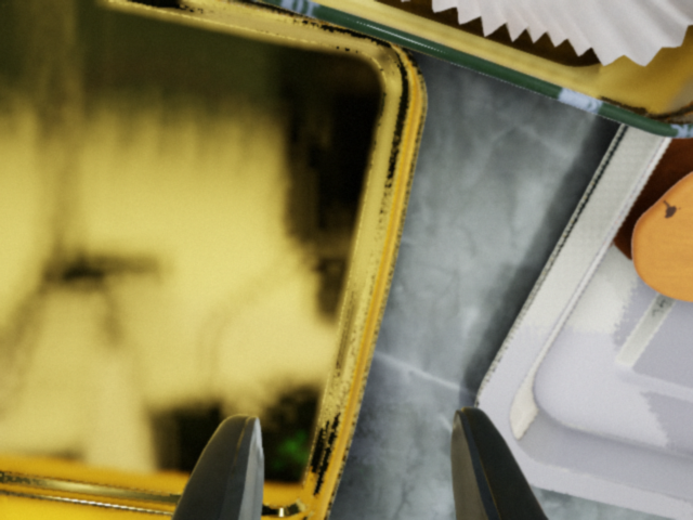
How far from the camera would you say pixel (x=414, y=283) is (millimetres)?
Roughly 182 mm.

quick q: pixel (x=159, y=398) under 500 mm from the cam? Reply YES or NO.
YES.

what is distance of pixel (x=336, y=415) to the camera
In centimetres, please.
The camera is 20 cm from pixel (x=336, y=415).

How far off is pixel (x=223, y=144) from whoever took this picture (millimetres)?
Approximately 161 mm.

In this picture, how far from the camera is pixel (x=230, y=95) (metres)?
The camera is 0.15 m from pixel (x=230, y=95).

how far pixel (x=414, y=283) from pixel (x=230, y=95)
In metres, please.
approx 0.07 m

